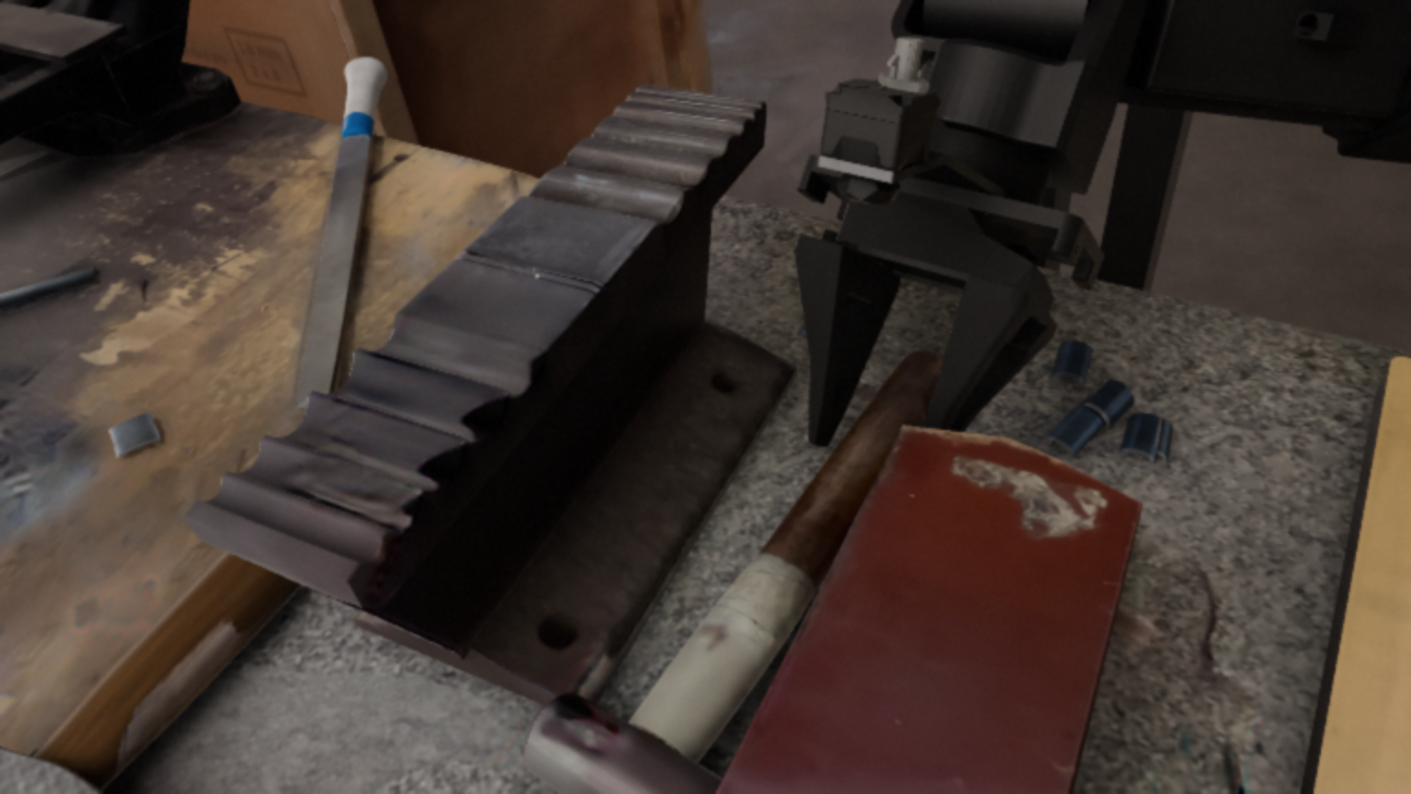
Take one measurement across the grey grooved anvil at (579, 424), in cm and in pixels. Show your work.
Actual span ~ 13.7 cm
Edge pixels: (437, 273), (692, 545)
Span in pixels = sqrt((692 - 437)**2 + (545 - 273)**2) = 373 px
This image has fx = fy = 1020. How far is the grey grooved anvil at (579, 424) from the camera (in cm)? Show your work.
Distance = focal length * actual span / span in pixels = 1020 * 13.7 / 373 = 37.5 cm
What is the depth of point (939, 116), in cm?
34.8
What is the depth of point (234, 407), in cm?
52.7
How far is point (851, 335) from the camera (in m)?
0.407
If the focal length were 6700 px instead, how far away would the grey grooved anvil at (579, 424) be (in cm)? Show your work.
Distance = focal length * actual span / span in pixels = 6700 * 13.7 / 373 = 246.1 cm
